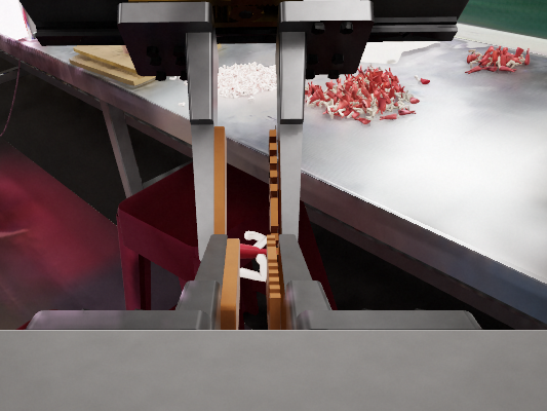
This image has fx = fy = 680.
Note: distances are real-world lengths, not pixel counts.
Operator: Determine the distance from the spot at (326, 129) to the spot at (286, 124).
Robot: 16.4 inches
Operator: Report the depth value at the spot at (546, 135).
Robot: 21.6 inches
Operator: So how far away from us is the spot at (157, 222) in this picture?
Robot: 44.5 inches
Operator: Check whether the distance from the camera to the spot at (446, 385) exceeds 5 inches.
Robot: Nope
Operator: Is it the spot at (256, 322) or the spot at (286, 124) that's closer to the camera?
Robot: The spot at (286, 124)
